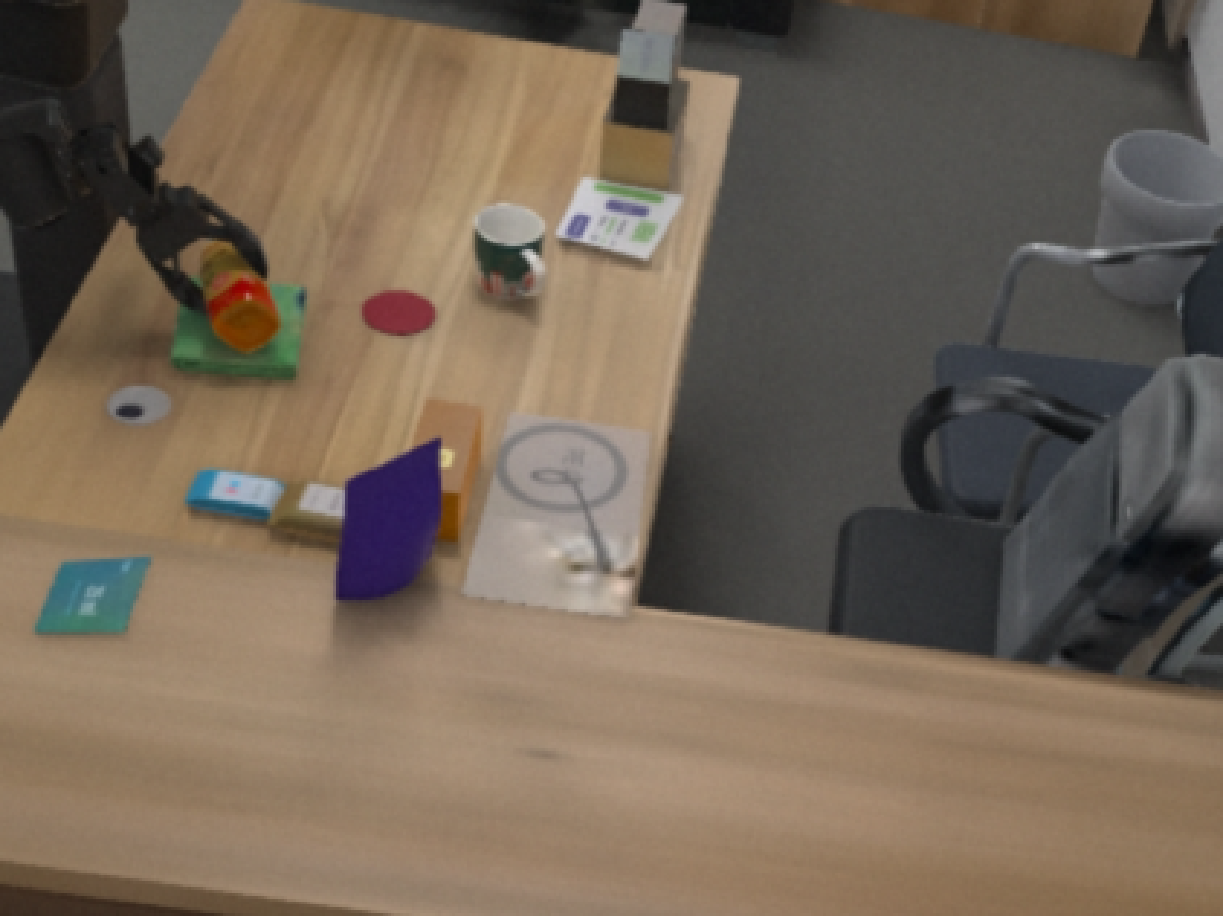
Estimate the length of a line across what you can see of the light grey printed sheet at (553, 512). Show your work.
True size ≈ 18.2 cm
Endpoints: (486, 503), (640, 525)
Apparent size = √((640 - 486)² + (525 - 503)²) = 156 px
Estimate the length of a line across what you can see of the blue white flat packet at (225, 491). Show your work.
True size ≈ 9.7 cm
Endpoints: (191, 486), (278, 500)
Apparent size = √((278 - 191)² + (500 - 486)²) = 88 px
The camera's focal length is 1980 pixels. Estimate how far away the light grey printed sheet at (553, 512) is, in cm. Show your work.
Depth = focal length × true size / apparent size = 1980 × 18.2 / 156 = 231.0 cm
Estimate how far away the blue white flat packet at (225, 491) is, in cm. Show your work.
Depth = focal length × true size / apparent size = 1980 × 9.7 / 88 = 218.2 cm
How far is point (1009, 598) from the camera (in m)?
2.799
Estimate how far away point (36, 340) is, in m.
2.946
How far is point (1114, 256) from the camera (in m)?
3.347
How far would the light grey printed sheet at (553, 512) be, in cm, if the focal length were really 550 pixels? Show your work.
Depth = focal length × true size / apparent size = 550 × 18.2 / 156 = 64.2 cm
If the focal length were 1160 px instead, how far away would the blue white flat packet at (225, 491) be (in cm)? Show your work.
Depth = focal length × true size / apparent size = 1160 × 9.7 / 88 = 127.9 cm
